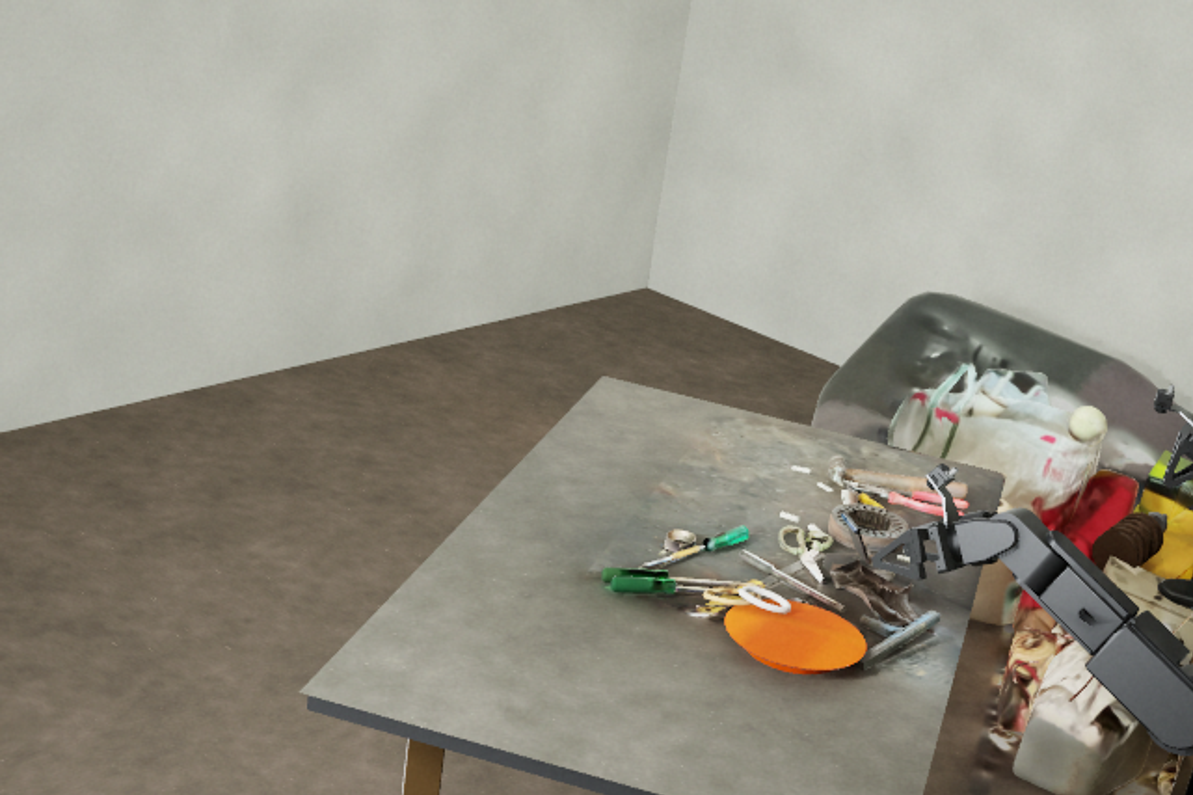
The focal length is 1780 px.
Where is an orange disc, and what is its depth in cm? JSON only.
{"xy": [823, 630], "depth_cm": 254.6}
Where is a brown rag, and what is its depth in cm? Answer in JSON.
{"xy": [875, 594], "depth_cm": 266.4}
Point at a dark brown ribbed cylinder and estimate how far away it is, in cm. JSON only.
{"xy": [1134, 546], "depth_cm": 413.6}
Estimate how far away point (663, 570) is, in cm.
264.4
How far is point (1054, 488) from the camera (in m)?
4.213
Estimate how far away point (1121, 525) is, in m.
4.204
